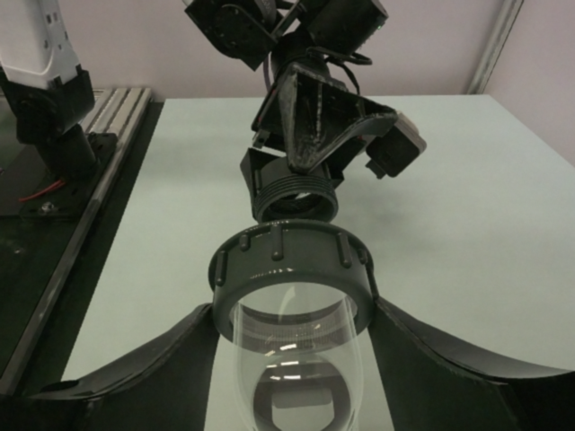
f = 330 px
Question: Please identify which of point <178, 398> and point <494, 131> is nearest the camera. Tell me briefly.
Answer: Looks like point <178, 398>.

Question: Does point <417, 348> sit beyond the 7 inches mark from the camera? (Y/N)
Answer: N

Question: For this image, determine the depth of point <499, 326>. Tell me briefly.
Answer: 13.5 inches, roughly.

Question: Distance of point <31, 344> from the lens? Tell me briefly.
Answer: About 12.6 inches from the camera.

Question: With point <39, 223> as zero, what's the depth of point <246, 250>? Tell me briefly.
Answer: Estimated -12.1 inches.

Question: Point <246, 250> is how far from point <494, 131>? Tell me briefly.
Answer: Straight line: 26.6 inches.

